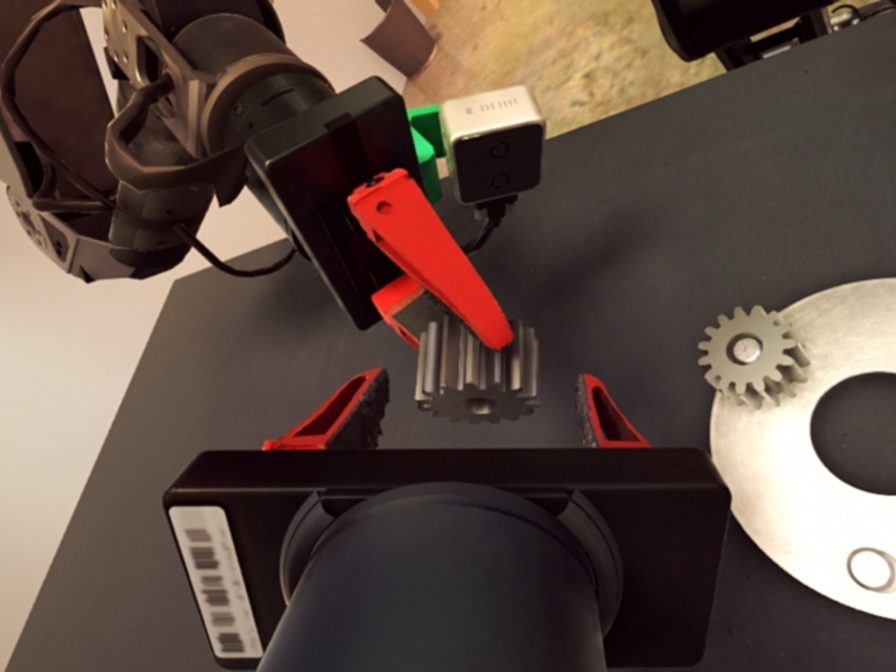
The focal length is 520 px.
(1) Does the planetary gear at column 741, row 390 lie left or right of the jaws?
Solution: right
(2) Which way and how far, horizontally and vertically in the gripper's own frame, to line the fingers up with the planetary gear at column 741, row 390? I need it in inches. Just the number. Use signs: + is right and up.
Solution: [4.3, -0.9]
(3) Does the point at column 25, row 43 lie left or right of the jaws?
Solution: left
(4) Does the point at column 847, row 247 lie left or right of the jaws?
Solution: right
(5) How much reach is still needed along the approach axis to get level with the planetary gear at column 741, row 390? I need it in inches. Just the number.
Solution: 1.1
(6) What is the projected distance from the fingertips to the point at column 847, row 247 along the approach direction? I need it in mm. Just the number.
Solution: 79
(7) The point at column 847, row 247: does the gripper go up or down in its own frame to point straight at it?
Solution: up
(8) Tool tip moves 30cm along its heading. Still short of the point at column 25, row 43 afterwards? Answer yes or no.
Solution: No
